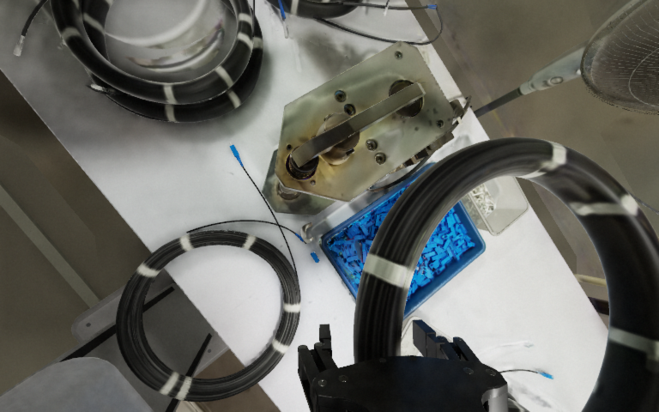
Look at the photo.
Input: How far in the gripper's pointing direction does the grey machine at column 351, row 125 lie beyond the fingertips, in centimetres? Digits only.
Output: 5.8
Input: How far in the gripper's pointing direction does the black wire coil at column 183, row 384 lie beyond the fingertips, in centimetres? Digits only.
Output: 26.5
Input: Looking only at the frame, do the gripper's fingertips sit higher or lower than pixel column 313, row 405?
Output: higher
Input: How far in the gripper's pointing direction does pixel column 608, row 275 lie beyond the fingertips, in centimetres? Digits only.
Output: 4.0
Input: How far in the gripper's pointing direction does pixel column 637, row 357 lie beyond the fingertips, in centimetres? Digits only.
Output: 2.0
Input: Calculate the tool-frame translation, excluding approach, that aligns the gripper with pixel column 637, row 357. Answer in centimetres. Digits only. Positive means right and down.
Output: [24.1, 3.7]
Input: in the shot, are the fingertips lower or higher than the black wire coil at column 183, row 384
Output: higher
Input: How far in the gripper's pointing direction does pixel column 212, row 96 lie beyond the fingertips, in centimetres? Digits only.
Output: 24.9
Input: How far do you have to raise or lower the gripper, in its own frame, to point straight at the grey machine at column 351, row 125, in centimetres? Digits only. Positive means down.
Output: -17.8
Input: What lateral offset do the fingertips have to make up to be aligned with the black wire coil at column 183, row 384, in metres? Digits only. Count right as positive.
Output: -0.262
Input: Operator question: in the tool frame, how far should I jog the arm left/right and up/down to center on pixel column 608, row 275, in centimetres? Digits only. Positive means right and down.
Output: [24.4, -3.0]
